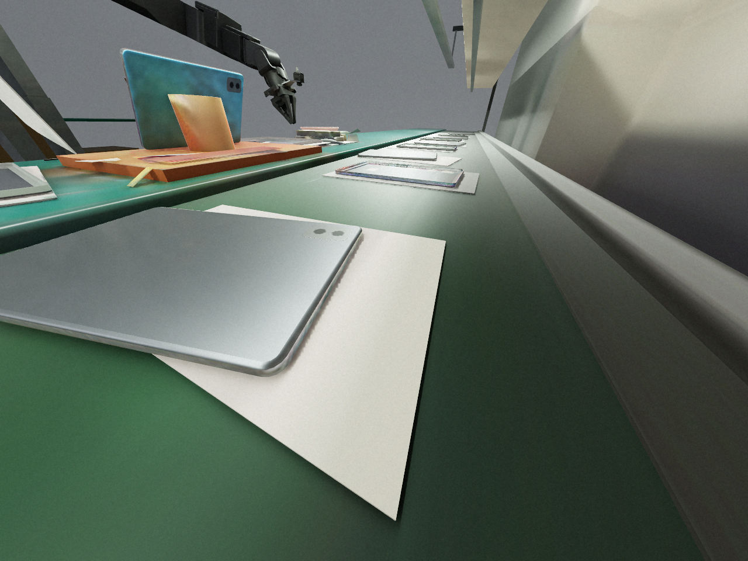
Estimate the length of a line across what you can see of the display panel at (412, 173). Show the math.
Physical size: about 26.4 cm
Edges: (340, 167), (459, 178)
Apparent size = sqrt((459 - 340)^2 + (178 - 167)^2) = 120 px
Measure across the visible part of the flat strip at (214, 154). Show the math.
Physical size: about 26.2 cm
Edges: (157, 161), (280, 147)
Apparent size = sqrt((280 - 157)^2 + (161 - 147)^2) = 124 px
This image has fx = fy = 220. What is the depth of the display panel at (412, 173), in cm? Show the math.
Depth = focal length * physical size / apparent size = 220 * 26.4 / 120 = 48.4 cm
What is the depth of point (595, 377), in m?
0.108
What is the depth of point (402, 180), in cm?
43.0
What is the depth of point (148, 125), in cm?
45.4
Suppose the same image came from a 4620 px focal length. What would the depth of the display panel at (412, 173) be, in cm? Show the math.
Depth = focal length * physical size / apparent size = 4620 * 26.4 / 120 = 1016.4 cm
